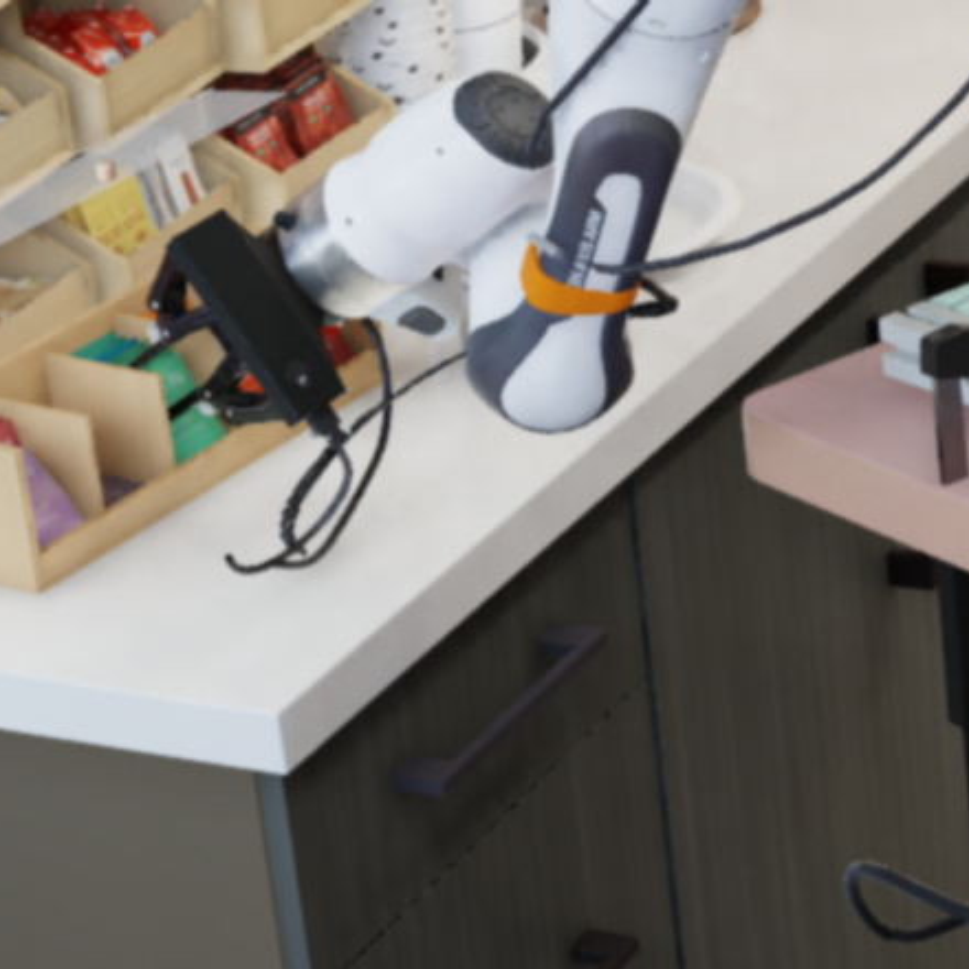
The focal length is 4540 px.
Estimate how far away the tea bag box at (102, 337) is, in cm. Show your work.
Real size ≈ 22.5 cm
Edge pixels: (20, 187), (191, 501)
Size in pixels = √((191 - 20)² + (501 - 187)²) = 358 px
Distance = focal length · real size / size in pixels = 4540 · 22.5 / 358 = 285.3 cm
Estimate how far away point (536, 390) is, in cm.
267.6
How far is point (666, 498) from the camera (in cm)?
302.0
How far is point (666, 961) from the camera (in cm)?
310.3
